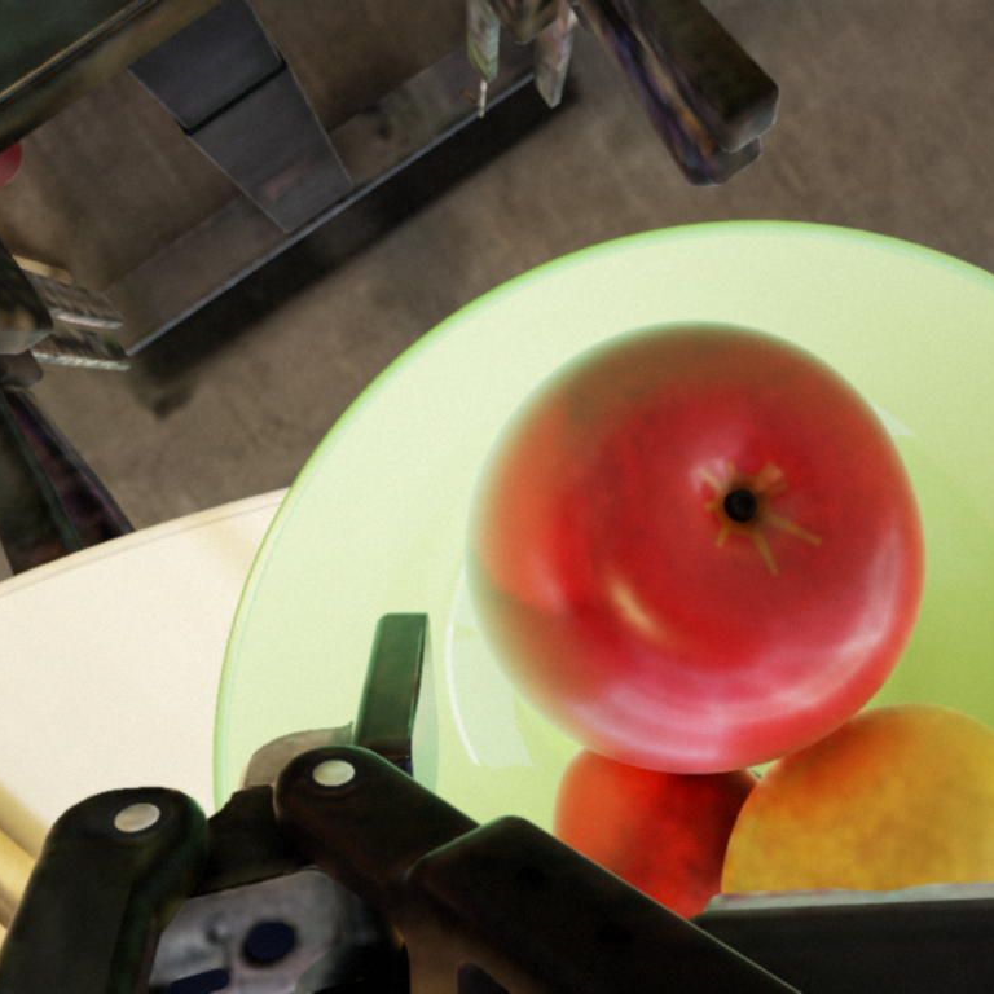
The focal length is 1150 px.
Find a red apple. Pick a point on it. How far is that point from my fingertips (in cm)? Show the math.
Where the fingertips would meet: pixel (717, 630), depth ≈ 17.2 cm
Red apple: pixel (746, 489), depth ≈ 17.1 cm
Forward = object depth - fingertip depth = 17.1 - 17.2 = -0.1 cm
Right of the fingertips ≈ 0.4 cm
Down from the fingertips ≈ -2.1 cm
Total distance = √(forward² + right² + down²) = √((-0.1)² + 0.4² + (-2.1)²) = 2.1 cm
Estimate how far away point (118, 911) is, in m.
0.10
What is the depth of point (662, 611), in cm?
16.2
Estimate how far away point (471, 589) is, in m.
0.19
